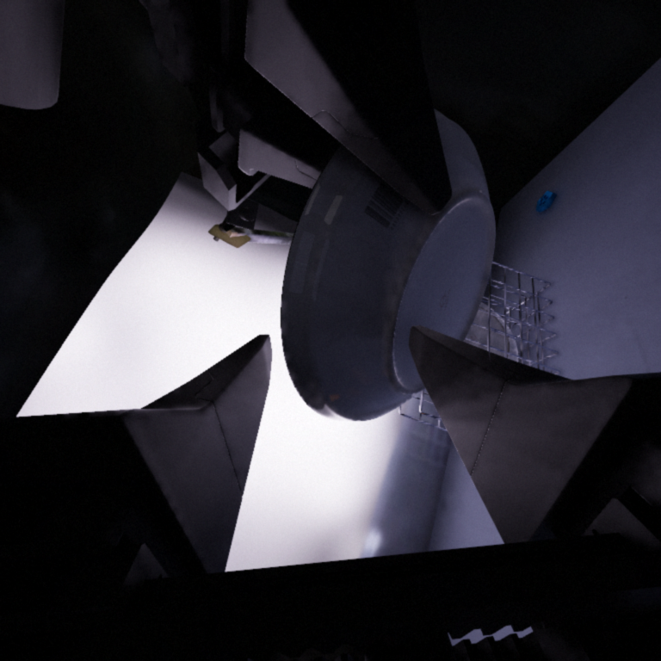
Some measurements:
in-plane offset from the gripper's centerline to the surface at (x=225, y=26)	Left: 3.5 cm; up: 10.1 cm
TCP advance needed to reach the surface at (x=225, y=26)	1.5 cm
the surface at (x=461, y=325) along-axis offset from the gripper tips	5.3 cm
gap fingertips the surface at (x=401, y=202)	5.9 cm
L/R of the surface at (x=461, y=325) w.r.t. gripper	Right
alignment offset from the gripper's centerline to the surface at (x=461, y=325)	Right: 8.9 cm; down: 2.2 cm
